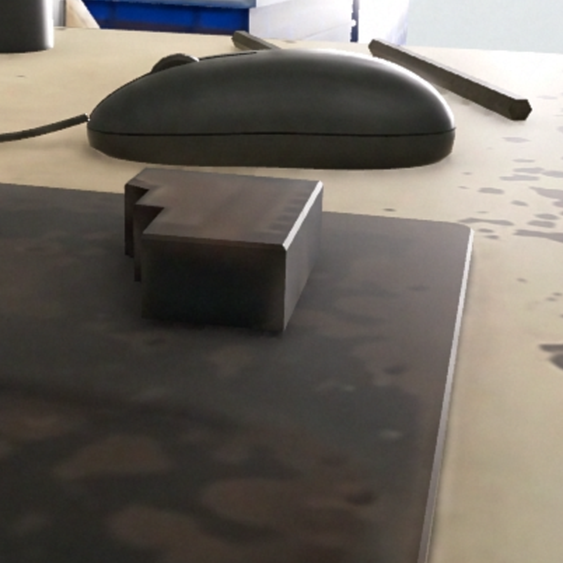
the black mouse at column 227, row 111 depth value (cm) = 32.7
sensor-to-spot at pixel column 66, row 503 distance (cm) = 13.6
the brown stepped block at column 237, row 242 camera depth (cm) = 18.6
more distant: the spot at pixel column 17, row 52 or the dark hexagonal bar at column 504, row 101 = spot at pixel column 17, row 52
